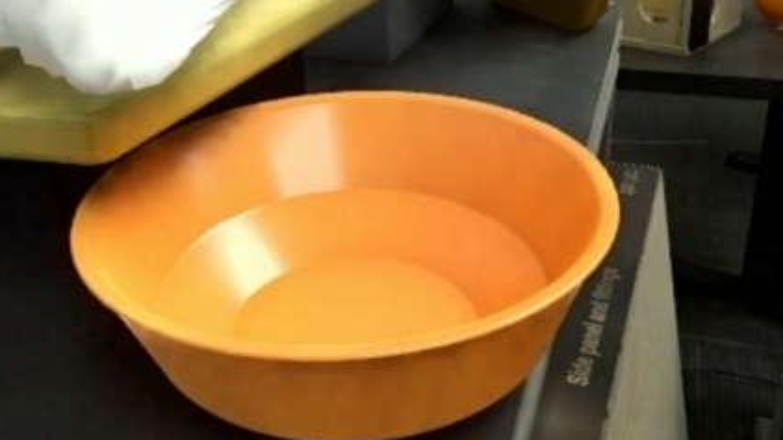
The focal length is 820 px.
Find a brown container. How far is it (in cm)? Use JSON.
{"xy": [576, 0], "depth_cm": 59.8}
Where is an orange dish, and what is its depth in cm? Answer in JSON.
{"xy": [386, 316], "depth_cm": 28.1}
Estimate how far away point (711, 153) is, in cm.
237.2
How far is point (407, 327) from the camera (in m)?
0.274
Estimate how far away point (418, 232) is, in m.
0.319
